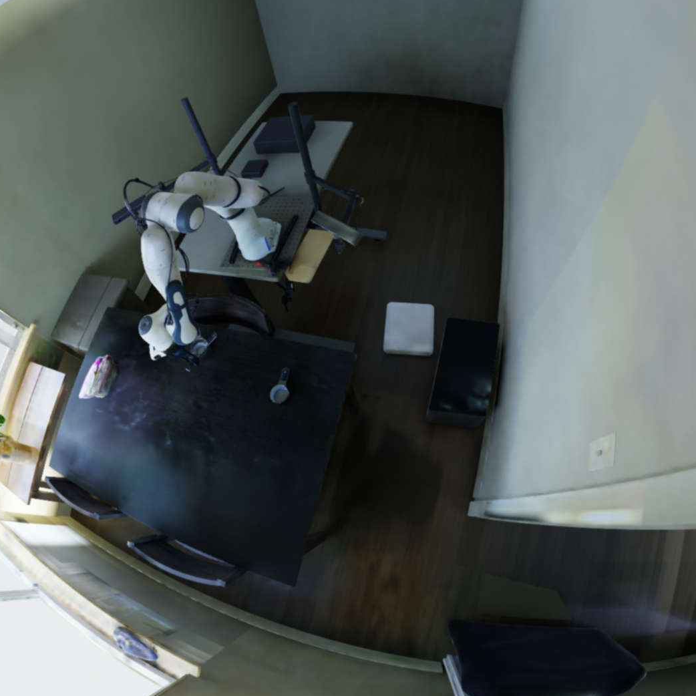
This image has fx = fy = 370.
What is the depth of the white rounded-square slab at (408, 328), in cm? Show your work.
True size ≈ 29.7 cm
Endpoints: (384, 327), (433, 330)
Size in pixels = √((433 - 384)² + (330 - 327)²) = 49 px
Depth = focal length × true size / size in pixels = 370 × 29.7 / 49 = 224.3 cm
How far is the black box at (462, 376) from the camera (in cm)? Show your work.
True size ≈ 58.4 cm
Endpoints: (454, 425), (472, 320)
Size in pixels = √((472 - 454)² + (425 - 320)²) = 107 px
Depth = focal length × true size / size in pixels = 370 × 58.4 / 107 = 201.9 cm
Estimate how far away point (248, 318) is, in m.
1.505
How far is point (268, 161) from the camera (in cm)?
175.5
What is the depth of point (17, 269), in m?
1.372
